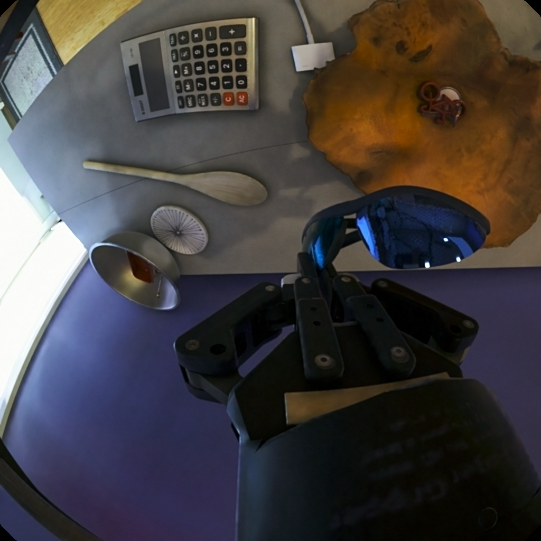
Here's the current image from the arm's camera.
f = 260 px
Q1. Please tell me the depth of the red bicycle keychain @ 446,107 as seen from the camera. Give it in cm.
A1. The red bicycle keychain @ 446,107 appears at a camera distance of 17.2cm.

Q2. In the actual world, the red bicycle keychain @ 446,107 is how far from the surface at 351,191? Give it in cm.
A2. The actual distance between the red bicycle keychain @ 446,107 and the surface at 351,191 is close to 15.3cm.

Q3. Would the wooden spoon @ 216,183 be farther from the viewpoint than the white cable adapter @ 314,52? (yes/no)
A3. Yes

